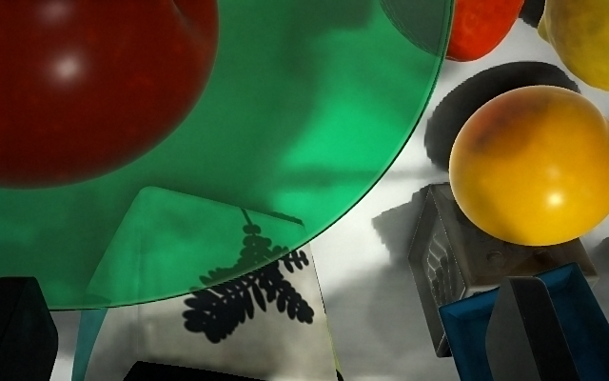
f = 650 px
<question>What's the distance to the spot at pixel x=593, y=72 from the camera position, in inches? Answer in a sentence.</question>
<answer>It's 7.3 inches away.</answer>
<question>Am I to the right of the round yellow fruit at x=555, y=185, meaning I should slide left? True or false?</question>
<answer>false</answer>
<question>How far ahead of your fingertips is the round yellow fruit at x=555, y=185, counting only the way the gripper faces, in inches? Tell me briefly.</question>
<answer>The round yellow fruit at x=555, y=185: 2.6 inches.</answer>
<question>Give the horizontal offset in the image from the fingertips to the spot at pixel x=593, y=72. Give it in inches. Tell me briefly.</question>
<answer>For the spot at pixel x=593, y=72: 3.5 inches right.</answer>
<question>Horizontal alignment with the spot at pixel x=244, y=371 requires moving which way, left or right? Answer in a sentence.</question>
<answer>It's left for the spot at pixel x=244, y=371.</answer>
<question>Left or right of the claw is the spot at pixel x=589, y=261? Answer in a sentence.</question>
<answer>For the spot at pixel x=589, y=261, it's right.</answer>
